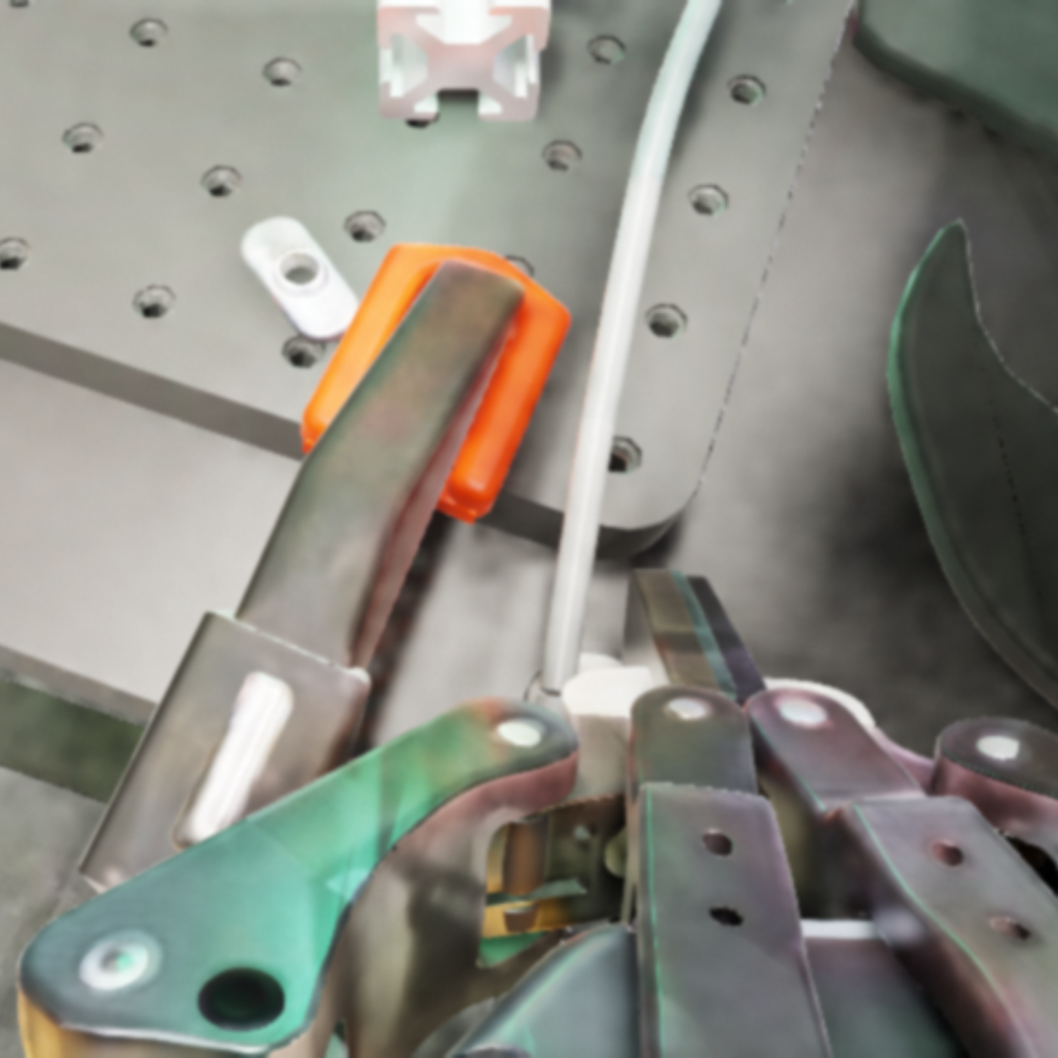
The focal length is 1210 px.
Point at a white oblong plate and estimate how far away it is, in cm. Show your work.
Position in the image: (314, 309)
Opposite edges: (273, 300), (328, 259)
Span in pixels = sqrt((328 - 273)**2 + (300 - 259)**2) = 69 px
Actual span ~ 1.1 cm
Distance from the camera = focal length * actual span / span in pixels = 1210 * 1.1 / 69 = 19.3 cm
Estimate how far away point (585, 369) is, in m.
0.186
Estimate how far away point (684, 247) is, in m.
0.195
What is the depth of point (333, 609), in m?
0.136
